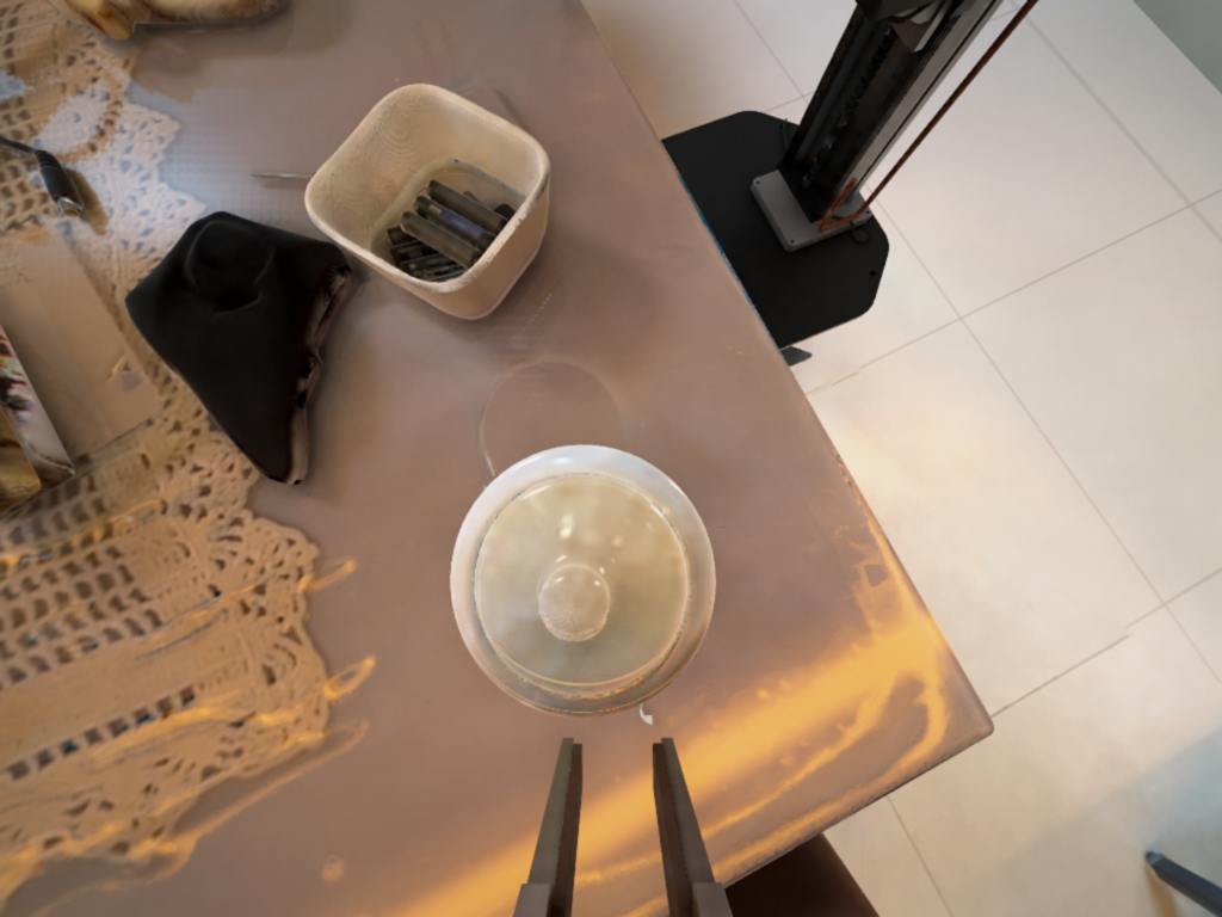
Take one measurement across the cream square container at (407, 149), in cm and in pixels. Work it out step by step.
Physical span ≈ 8.9 cm
Opposite edges: (384, 276), (492, 113)
Span in the image = sqrt((492 - 384)^2 + (276 - 113)^2) = 196 px
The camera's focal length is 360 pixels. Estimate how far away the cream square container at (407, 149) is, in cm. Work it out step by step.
Distance from the camera = focal length * physical span / span in the image = 360 * 8.9 / 196 = 16.3 cm
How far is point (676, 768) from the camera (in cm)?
11.0
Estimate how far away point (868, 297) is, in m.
0.711
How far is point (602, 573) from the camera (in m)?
0.067
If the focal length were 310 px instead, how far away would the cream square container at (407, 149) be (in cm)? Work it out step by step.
Distance from the camera = focal length * physical span / span in the image = 310 * 8.9 / 196 = 14.1 cm
